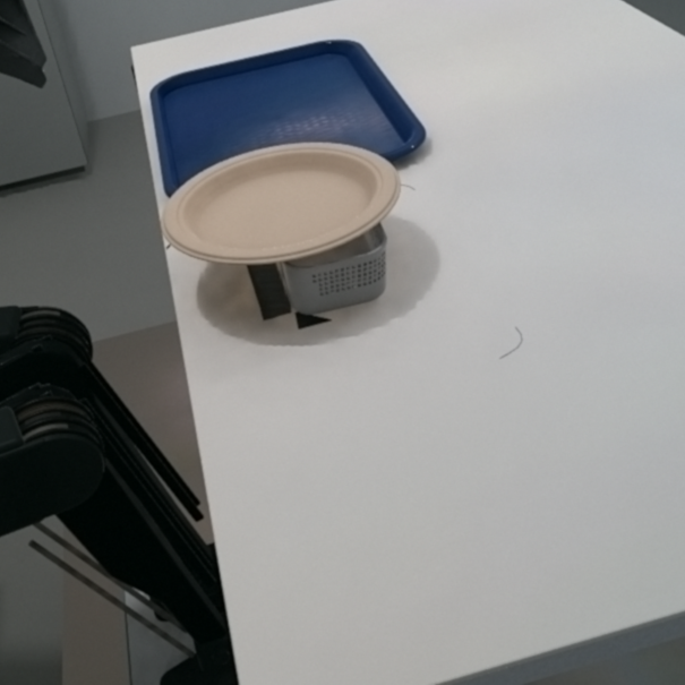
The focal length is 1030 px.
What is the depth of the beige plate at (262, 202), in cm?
94.1
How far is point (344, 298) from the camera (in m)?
0.91
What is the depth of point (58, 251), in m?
2.71
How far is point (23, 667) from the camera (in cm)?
157.3
